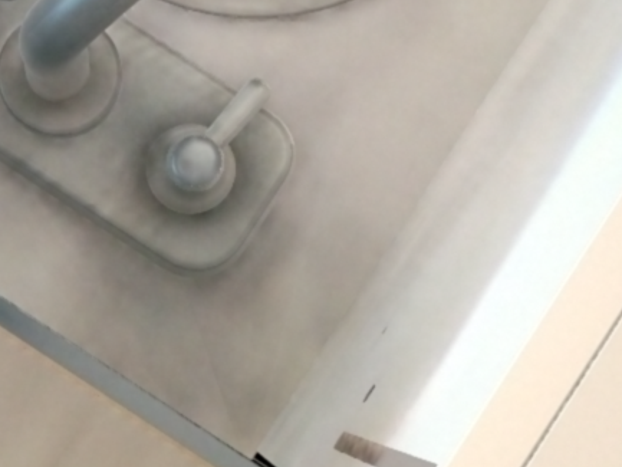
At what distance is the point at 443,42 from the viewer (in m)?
0.904

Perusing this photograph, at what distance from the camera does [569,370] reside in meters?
0.506

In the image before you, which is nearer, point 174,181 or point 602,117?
point 602,117

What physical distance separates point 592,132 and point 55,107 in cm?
30.7

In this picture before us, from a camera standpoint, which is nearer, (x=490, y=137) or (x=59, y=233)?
(x=490, y=137)

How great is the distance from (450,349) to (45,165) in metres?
0.307

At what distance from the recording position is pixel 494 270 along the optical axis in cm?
60.8

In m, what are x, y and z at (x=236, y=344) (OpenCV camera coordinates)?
(-0.024, 0.035, 0.895)

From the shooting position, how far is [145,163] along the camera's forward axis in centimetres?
88.0

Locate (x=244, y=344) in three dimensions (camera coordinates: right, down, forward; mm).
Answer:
(-21, 35, 895)

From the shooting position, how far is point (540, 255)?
1.822 ft

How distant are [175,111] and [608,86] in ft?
0.928

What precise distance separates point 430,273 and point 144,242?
0.172 meters

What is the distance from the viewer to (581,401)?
19.93 inches

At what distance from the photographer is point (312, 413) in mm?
794

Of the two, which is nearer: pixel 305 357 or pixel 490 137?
pixel 490 137

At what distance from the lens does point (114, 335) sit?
0.891m
